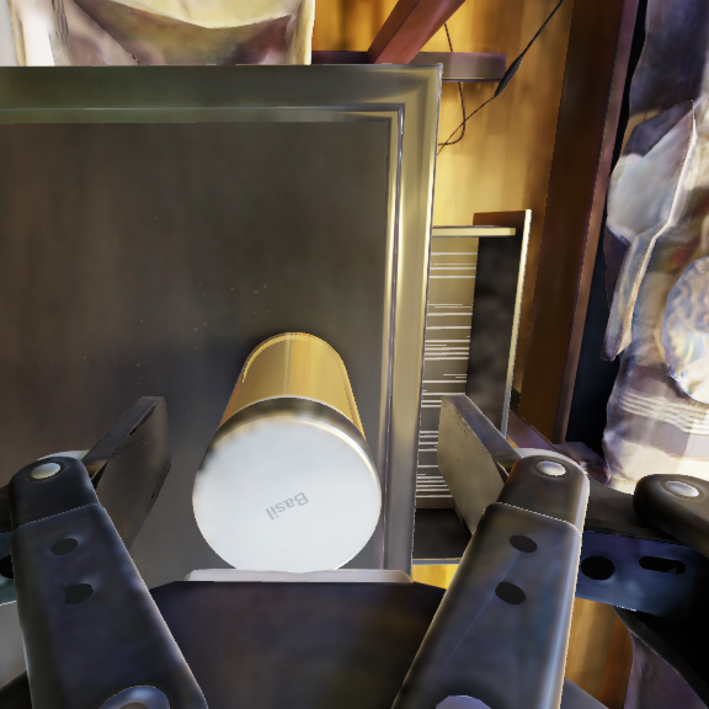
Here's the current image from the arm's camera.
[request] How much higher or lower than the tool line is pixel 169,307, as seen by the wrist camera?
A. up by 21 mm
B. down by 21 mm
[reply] A
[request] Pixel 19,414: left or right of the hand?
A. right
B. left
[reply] B
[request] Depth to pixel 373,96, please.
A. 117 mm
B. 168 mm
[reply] B
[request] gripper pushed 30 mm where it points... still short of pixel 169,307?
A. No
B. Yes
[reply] B
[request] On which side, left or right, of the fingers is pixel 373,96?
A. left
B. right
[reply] B
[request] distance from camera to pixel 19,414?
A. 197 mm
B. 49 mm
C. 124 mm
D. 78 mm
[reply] A
